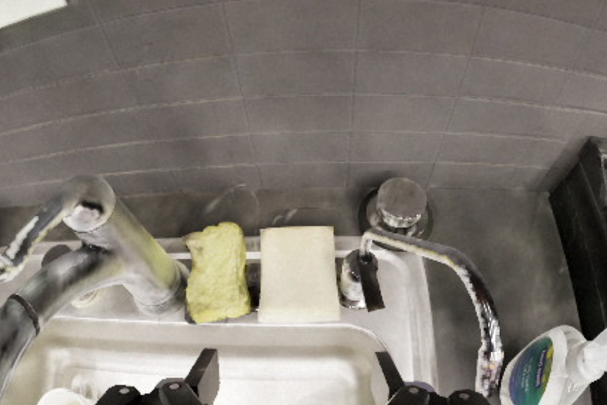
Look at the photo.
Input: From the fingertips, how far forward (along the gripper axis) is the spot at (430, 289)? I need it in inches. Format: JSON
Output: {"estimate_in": 8.2}
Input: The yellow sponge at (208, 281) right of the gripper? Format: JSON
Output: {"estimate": false}
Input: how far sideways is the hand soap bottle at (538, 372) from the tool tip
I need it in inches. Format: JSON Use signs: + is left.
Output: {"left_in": -7.8}
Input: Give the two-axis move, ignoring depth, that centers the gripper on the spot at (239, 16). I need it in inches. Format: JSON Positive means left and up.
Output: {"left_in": 1.7, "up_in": 8.3}
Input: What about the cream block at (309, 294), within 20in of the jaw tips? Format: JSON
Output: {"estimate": true}
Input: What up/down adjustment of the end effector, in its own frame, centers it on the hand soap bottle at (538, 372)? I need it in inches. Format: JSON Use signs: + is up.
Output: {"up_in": -2.4}
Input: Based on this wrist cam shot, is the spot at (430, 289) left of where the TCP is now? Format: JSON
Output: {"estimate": false}
